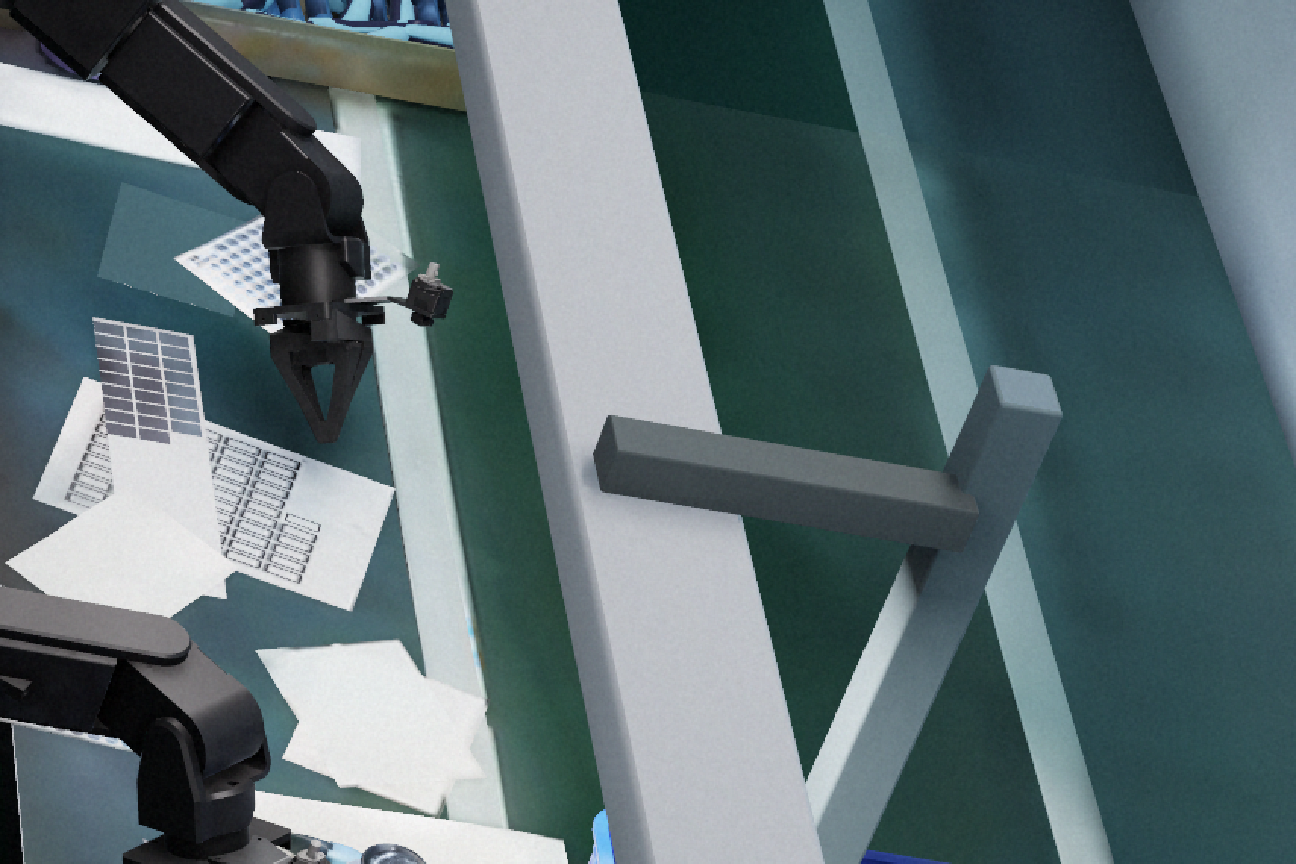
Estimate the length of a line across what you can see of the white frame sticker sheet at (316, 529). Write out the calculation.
Physical size ~ 12.6 cm
Edges: (214, 493), (372, 550)
Size in the image = sqrt((372 - 214)**2 + (550 - 493)**2) = 168 px
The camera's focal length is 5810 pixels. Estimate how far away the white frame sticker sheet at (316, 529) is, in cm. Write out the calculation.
Depth = focal length * physical size / size in the image = 5810 * 12.6 / 168 = 435.8 cm
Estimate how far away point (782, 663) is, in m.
4.39
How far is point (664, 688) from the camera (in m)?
3.03
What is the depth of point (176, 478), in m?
4.33
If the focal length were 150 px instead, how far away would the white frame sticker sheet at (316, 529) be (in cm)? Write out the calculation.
Depth = focal length * physical size / size in the image = 150 * 12.6 / 168 = 11.2 cm
